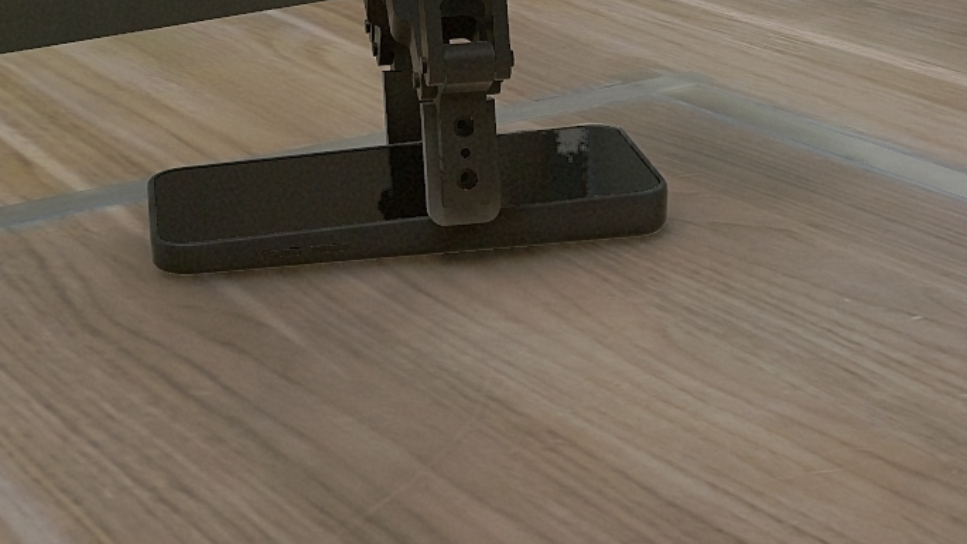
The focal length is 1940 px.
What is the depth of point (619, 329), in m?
0.551
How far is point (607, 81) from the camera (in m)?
0.793
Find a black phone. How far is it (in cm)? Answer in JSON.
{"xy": [289, 222], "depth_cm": 61.0}
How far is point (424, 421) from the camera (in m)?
0.500
